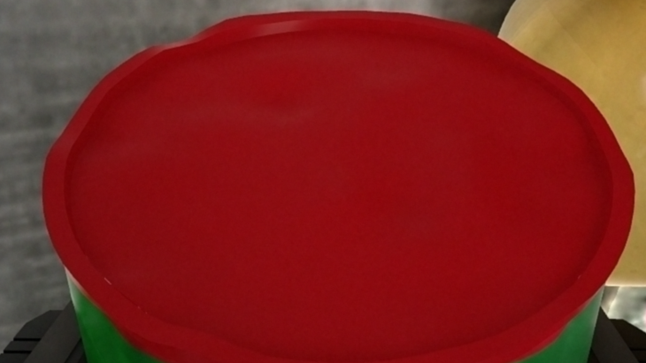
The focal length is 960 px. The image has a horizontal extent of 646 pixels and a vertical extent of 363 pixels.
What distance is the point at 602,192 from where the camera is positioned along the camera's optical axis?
107 mm

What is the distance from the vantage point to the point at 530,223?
0.103 m

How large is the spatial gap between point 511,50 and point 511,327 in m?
0.048

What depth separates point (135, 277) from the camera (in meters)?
0.097

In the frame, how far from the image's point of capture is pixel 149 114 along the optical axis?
0.119 metres

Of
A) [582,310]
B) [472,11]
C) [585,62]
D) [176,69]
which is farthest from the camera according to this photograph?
[472,11]

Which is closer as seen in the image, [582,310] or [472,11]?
[582,310]

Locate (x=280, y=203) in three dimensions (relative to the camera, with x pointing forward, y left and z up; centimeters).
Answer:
(10.6, 0.5, -0.2)

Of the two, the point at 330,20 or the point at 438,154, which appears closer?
the point at 438,154

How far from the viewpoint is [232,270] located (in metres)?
0.099

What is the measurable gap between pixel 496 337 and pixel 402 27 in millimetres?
57

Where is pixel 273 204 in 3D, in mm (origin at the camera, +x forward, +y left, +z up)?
(106, 6, -3)

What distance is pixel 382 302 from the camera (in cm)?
9.5

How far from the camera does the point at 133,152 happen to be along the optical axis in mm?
112

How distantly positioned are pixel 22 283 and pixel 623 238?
157mm

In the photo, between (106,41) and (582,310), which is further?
(106,41)

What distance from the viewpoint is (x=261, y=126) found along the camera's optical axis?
11.7 cm

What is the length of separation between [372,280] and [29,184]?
13.2 cm

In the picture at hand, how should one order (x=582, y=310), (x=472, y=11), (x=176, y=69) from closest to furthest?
1. (x=582, y=310)
2. (x=176, y=69)
3. (x=472, y=11)

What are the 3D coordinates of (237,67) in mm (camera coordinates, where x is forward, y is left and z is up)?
(128, 11, 15)

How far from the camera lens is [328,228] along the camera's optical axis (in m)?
0.103

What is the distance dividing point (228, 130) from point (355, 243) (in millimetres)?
24
